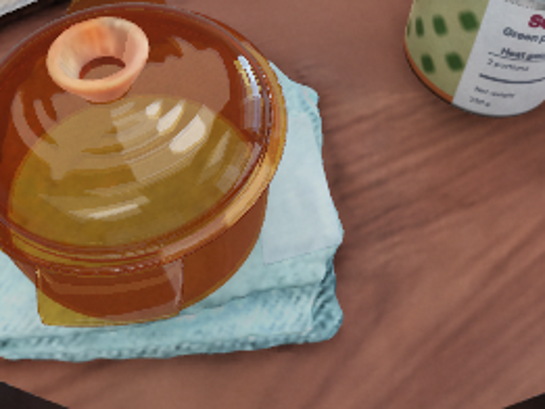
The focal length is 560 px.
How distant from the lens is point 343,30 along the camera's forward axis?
22.2cm

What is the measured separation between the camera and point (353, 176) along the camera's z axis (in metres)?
0.184

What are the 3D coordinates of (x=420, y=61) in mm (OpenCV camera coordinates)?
(57, -53, 201)

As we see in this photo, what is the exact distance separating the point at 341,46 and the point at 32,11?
139 mm

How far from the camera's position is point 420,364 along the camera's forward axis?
15.2 centimetres

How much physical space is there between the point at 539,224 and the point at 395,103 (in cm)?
6.9

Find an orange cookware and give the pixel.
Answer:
(65, 182)

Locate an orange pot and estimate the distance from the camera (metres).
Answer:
(172,284), 0.115 metres

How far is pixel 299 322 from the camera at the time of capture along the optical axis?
152 mm

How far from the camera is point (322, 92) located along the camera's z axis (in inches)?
8.00

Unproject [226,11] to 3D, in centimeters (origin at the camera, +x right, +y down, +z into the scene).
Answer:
(-2.0, -8.2, 22.6)

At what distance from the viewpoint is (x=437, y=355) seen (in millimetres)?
153

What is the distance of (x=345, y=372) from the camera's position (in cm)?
15.0

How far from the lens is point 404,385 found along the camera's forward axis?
0.148m
